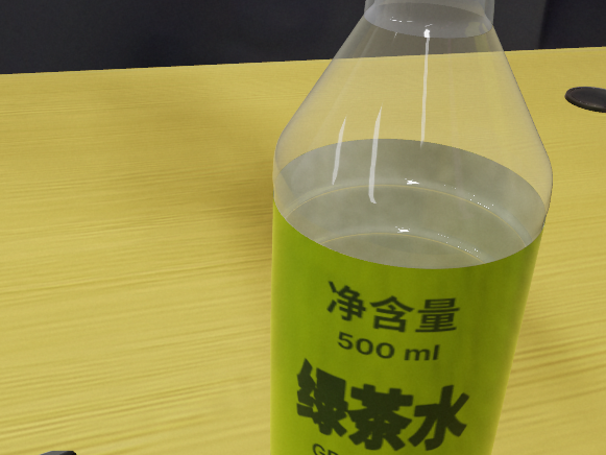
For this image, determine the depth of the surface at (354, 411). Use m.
0.169 metres
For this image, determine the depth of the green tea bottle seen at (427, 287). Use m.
0.149 metres
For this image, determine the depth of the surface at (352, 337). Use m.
0.159 metres
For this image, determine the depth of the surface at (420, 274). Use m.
0.147 metres
